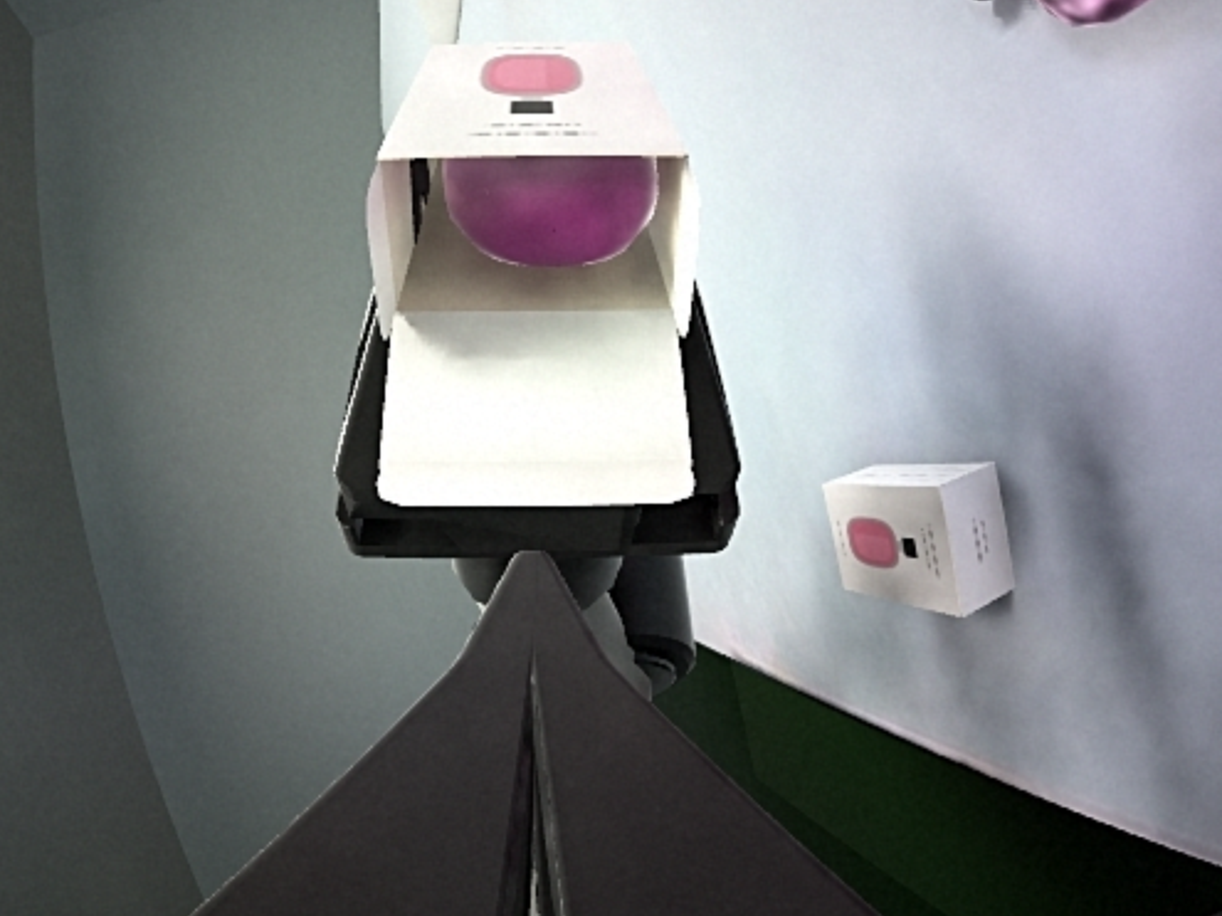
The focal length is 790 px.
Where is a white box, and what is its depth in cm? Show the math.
Position in the image: (541, 354)
Endpoints: (372, 274), (693, 274)
Size in the image = 693 − 372 = 321 px
Physical size ≈ 4.9 cm
Distance = focal length × physical size ÷ size in the image = 790 × 4.9 ÷ 321 = 12.1 cm
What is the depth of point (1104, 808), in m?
0.19
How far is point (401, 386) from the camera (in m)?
0.12
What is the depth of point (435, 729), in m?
0.06
